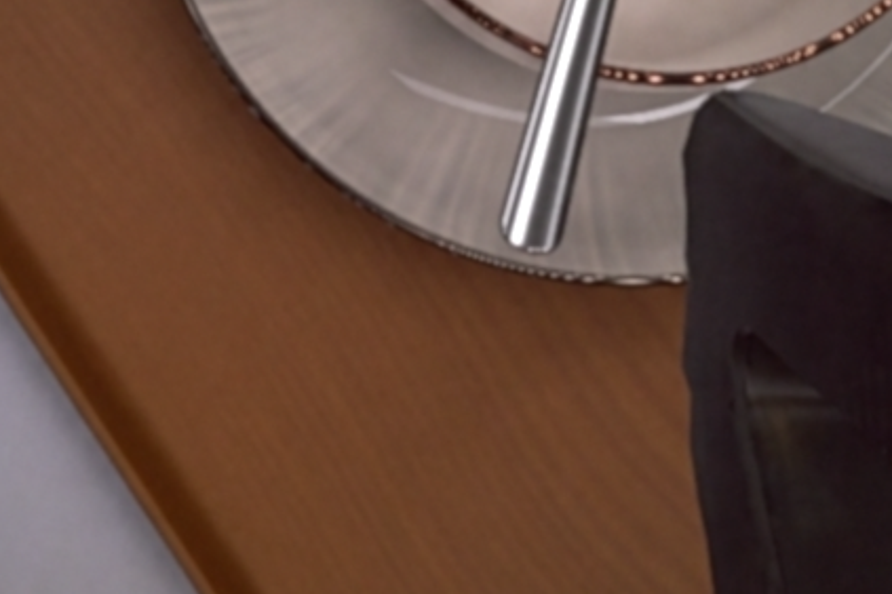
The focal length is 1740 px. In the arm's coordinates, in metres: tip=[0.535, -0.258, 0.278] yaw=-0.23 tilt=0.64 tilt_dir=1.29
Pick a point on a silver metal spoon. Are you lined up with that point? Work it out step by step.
Silver metal spoon: at (532, 209)
Spot straight below the gripper: (233, 306)
Offset right in the picture ≈ 0.046 m
Offset up in the picture ≈ 0.013 m
Picture right, in the arm's axes = (cos(yaw), sin(yaw)) = (cos(-0.23), sin(-0.23)) = (0.974, -0.228)
Picture up, in the arm's axes = (-sin(yaw), cos(yaw)) = (0.228, 0.974)
Move = offset right × picture right + offset up × picture up = 0.046 × (0.974, -0.228) + 0.013 × (0.228, 0.974) = (0.048, 0.002) m
New position = tip + move = (0.535, -0.258) + (0.048, 0.002) = (0.583, -0.256) m
Distance to move = √(0.048² + 0.002²) = 0.048 m
Lined up (within 0.02 m)? 0.048 ≥ 0.02, so no
